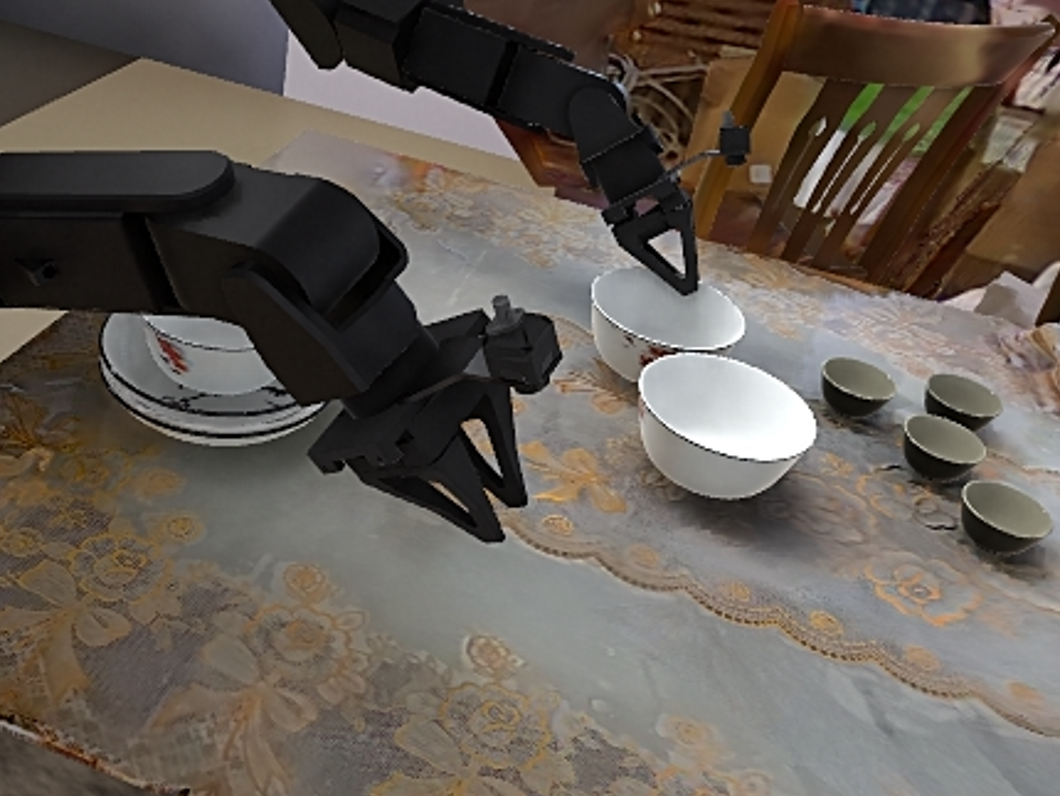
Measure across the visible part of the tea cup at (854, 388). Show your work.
True size ≈ 6.4 cm
Edge pixels: (821, 388), (896, 388)
Apparent size = 896 − 821 = 75 px
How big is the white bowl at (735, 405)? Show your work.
True size ≈ 13.0 cm
Edge pixels: (640, 425), (815, 425)
Apparent size = 815 − 640 = 175 px
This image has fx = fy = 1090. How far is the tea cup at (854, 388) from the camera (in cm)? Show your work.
Distance = focal length × true size ÷ apparent size = 1090 × 6.4 ÷ 75 = 93.0 cm
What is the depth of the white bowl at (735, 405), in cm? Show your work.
Distance = focal length × true size ÷ apparent size = 1090 × 13.0 ÷ 175 = 81.0 cm
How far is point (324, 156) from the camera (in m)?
1.257
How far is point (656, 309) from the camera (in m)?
0.990
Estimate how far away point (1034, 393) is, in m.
1.012
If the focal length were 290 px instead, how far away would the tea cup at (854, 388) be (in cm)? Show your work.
Distance = focal length × true size ÷ apparent size = 290 × 6.4 ÷ 75 = 24.7 cm
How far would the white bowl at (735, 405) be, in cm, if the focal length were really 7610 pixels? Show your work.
Distance = focal length × true size ÷ apparent size = 7610 × 13.0 ÷ 175 = 565.3 cm
